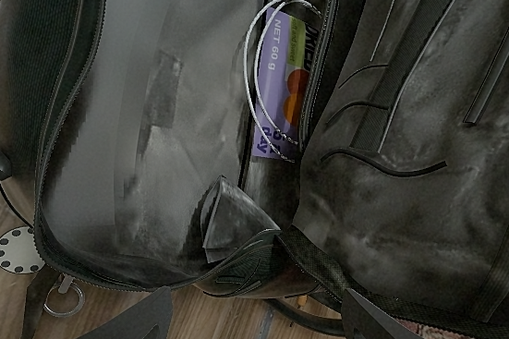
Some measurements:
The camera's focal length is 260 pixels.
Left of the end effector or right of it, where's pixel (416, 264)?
Right
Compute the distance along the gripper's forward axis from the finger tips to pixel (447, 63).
Approximately 8.4 cm
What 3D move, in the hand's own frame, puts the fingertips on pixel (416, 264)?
Right: 9.2 cm, down: 1.1 cm, forward: 4.0 cm
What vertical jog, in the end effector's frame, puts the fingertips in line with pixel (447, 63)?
Up: 9.8 cm
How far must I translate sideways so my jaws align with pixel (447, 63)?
Right: 11.0 cm
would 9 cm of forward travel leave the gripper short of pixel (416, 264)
No
